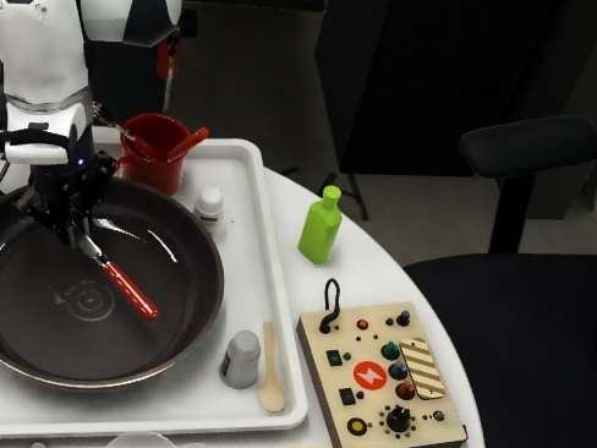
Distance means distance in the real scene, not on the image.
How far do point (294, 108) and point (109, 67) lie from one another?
1.761 ft

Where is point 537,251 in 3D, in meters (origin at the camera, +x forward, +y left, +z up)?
(2.501, -0.551, -0.064)

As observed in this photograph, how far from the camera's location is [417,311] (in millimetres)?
1366

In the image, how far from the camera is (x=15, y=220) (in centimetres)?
130.4

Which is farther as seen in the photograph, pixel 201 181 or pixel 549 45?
pixel 549 45

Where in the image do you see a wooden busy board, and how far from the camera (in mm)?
[404,409], 1210 mm

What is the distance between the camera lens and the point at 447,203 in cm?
255.0

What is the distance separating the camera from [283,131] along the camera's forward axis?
261.0 centimetres

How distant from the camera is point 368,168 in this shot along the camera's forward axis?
8.335ft

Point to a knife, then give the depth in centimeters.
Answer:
(147, 311), 120.3 centimeters

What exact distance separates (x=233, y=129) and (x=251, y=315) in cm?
132.6

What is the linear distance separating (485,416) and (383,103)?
3.152 feet

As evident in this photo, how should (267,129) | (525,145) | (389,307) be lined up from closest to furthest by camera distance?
(389,307)
(525,145)
(267,129)

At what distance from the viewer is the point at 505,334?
1719 mm

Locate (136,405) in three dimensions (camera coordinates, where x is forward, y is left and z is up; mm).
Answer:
(1191, 182, -204)

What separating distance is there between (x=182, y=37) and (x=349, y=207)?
67.7 centimetres

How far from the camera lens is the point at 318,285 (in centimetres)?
136.3

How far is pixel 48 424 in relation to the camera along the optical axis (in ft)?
3.70

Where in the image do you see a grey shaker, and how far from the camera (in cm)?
[247,344], 118.9 cm

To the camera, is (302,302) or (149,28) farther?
(302,302)
